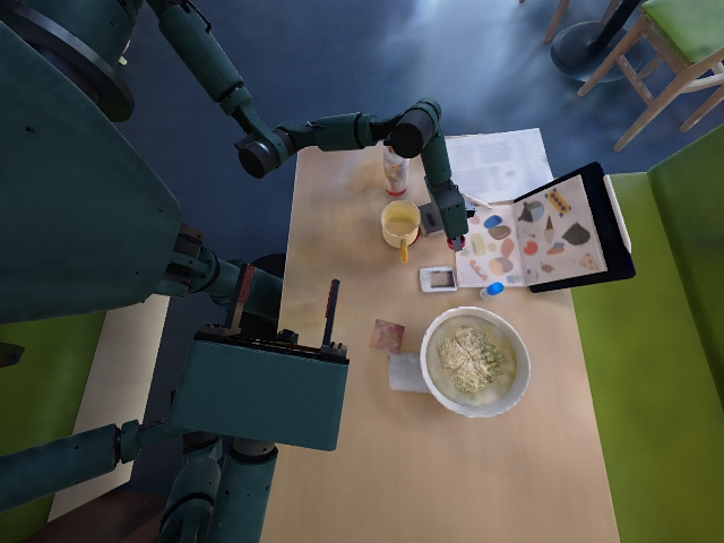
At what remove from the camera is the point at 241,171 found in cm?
177.3

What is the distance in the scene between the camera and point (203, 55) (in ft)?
1.35

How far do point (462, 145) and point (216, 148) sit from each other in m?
1.83

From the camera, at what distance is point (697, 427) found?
72.8cm

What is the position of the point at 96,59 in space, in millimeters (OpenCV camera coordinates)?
(-346, -277, 333)

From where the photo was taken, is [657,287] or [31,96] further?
[657,287]

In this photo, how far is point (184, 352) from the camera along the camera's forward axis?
1.47 m

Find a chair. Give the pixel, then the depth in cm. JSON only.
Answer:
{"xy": [703, 20], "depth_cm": 107.5}

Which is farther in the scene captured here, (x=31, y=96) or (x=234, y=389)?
(x=31, y=96)

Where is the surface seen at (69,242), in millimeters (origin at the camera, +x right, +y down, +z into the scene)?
(-373, -37, 326)

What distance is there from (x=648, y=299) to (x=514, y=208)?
2.011 feet

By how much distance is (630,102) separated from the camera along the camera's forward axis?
1.53 meters

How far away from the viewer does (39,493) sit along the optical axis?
1.088 feet

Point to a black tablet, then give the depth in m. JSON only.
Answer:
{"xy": [619, 259], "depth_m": 0.481}

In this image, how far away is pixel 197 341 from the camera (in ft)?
0.78

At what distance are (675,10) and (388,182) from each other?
1.64 m

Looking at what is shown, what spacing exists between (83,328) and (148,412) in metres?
0.61

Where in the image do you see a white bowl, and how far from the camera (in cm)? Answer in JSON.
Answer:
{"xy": [487, 402], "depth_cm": 49.9}

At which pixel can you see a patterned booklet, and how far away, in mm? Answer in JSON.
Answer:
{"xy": [571, 247], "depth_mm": 547}

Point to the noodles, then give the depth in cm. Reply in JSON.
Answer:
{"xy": [455, 352], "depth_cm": 52.8}

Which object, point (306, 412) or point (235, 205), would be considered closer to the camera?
point (306, 412)

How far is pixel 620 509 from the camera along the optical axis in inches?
27.57
